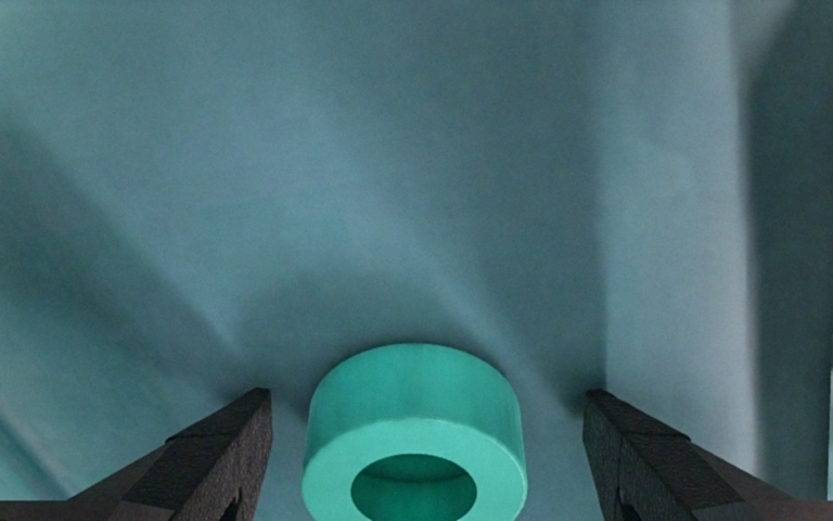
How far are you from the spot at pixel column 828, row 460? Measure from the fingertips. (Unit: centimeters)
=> 8.9 cm.
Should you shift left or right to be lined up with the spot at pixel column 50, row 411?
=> Left.
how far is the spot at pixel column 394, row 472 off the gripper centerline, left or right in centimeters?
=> Left by 0.7 cm.
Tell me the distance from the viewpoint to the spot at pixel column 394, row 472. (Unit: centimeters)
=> 19.7 cm.
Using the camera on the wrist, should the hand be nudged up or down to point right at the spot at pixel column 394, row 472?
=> Down.
